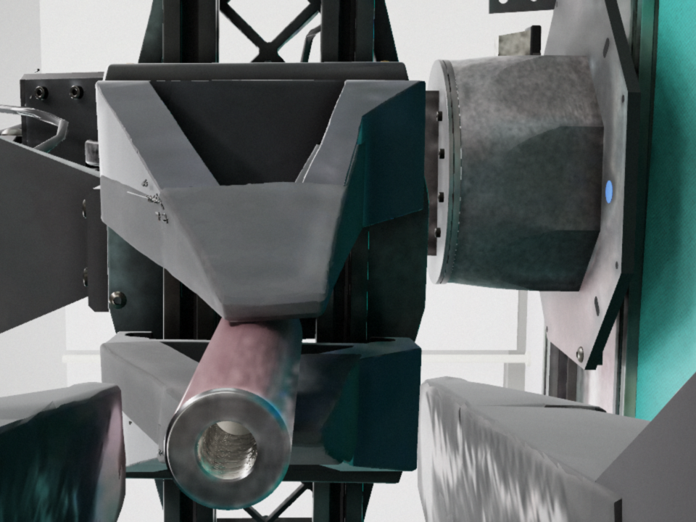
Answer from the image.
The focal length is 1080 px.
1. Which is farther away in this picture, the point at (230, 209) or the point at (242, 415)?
the point at (230, 209)
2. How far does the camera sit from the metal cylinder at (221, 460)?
approximately 10.9 cm
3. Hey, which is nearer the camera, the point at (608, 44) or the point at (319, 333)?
the point at (319, 333)
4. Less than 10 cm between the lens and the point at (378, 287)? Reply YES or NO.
NO
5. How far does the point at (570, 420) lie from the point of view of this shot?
approximately 8.2 cm
